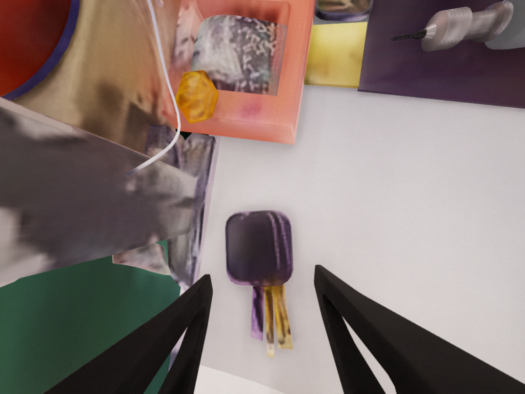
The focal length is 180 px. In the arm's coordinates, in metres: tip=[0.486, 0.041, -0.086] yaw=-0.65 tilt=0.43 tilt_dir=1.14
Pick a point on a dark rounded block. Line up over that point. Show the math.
Dark rounded block: pixel (264, 234)
Where the gripper would land: (264, 272)
Offset right in the picture ~ 0.001 m
Offset up in the picture ~ 0.023 m
Picture right, in the arm's axes = (cos(yaw), sin(yaw)) = (cos(-0.65), sin(-0.65)) = (0.796, -0.605)
Picture up, in the arm's axes = (-sin(yaw), cos(yaw)) = (0.605, 0.796)
Move = offset right * picture right + offset up * picture up = 0.001 * (0.796, -0.605) + 0.023 * (0.605, 0.796) = (0.015, 0.018) m
Goal = tip + move = (0.486, 0.041) + (0.015, 0.018) = (0.501, 0.059) m
Length of the move = sqrt(0.015**2 + 0.018**2) = 0.023 m
Lined up already (within 0.02 m)? 0.023 >= 0.02, so no
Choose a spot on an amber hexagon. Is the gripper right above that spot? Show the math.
Amber hexagon: pixel (203, 93)
Where the gripper would land: (264, 272)
Offset right in the picture ~ -0.028 m
Offset up in the picture ~ 0.108 m
Picture right, in the arm's axes = (cos(yaw), sin(yaw)) = (cos(-0.65), sin(-0.65)) = (0.796, -0.605)
Picture up, in the arm's axes = (-sin(yaw), cos(yaw)) = (0.605, 0.796)
Move = offset right * picture right + offset up * picture up = -0.028 * (0.796, -0.605) + 0.108 * (0.605, 0.796) = (0.043, 0.103) m
Goal = tip + move = (0.486, 0.041) + (0.043, 0.103) = (0.529, 0.144) m
Length of the move = sqrt(0.043**2 + 0.103**2) = 0.112 m
Lined up (within 0.02 m)? 0.112 >= 0.02, so no
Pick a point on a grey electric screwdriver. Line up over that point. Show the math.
Grey electric screwdriver: pixel (509, 32)
Where the gripper would land: (264, 272)
Offset right in the picture ~ 0.147 m
Offset up in the picture ~ 0.133 m
Picture right, in the arm's axes = (cos(yaw), sin(yaw)) = (cos(-0.65), sin(-0.65)) = (0.796, -0.605)
Picture up, in the arm's axes = (-sin(yaw), cos(yaw)) = (0.605, 0.796)
Move = offset right * picture right + offset up * picture up = 0.147 * (0.796, -0.605) + 0.133 * (0.605, 0.796) = (0.197, 0.017) m
Goal = tip + move = (0.486, 0.041) + (0.197, 0.017) = (0.683, 0.058) m
Length of the move = sqrt(0.197**2 + 0.017**2) = 0.198 m
Lined up already (within 0.02 m)? 0.198 >= 0.02, so no
